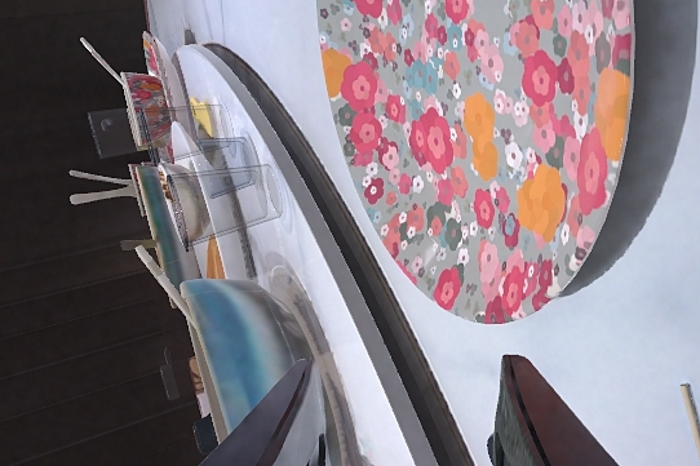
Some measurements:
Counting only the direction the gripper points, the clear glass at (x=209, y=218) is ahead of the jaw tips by 28.4cm.
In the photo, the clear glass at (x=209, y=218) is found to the left of the gripper.
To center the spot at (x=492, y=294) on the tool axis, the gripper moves 3.3cm right and 6.3cm down.
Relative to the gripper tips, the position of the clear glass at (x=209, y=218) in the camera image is higher.
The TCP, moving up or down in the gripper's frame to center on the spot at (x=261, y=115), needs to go 9.1cm down.
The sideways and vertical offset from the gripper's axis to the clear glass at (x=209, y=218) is 14.0cm left and 13.1cm down.
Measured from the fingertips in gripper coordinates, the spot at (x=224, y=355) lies 12.5cm left, 20.4cm down and 22.4cm forward.
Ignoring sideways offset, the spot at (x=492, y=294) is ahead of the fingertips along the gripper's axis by 10.8cm.
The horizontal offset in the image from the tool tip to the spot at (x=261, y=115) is 12.0cm left.
